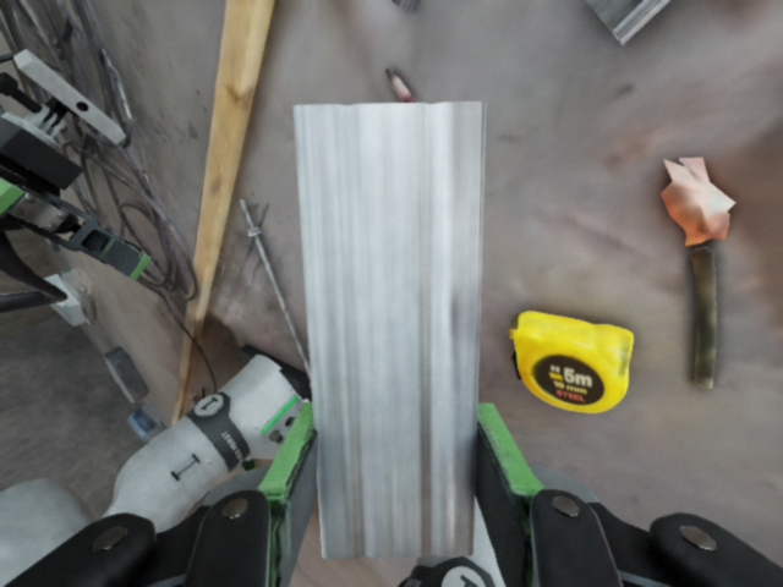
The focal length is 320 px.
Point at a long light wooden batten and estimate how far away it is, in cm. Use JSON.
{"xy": [217, 181], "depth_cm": 38.3}
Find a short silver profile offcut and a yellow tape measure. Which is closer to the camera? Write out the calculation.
Short silver profile offcut: at (408, 267), depth ≈ 8.1 cm
Yellow tape measure: at (551, 365), depth ≈ 22.5 cm
Depths: 8.1 < 22.5
Closer: short silver profile offcut
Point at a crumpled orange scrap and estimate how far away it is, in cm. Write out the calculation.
Position in the image: (689, 208)
Opposite edges: (679, 165), (717, 238)
Span in the image = √((717 − 679)² + (238 − 165)²) = 82 px
Physical span ≈ 4.5 cm
Depth = focal length × physical span ÷ span in the image = 320 × 4.5 ÷ 82 = 17.6 cm
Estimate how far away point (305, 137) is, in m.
0.076
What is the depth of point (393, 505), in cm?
9.2
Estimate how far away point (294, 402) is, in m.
0.543
